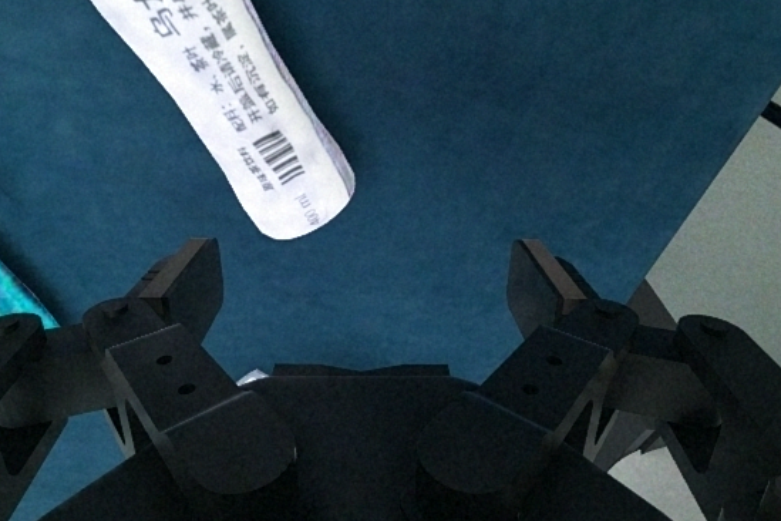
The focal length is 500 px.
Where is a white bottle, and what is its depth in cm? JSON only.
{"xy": [234, 73], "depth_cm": 22.6}
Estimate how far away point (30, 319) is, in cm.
9.8
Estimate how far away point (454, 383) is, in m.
0.08
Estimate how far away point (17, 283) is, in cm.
34.1
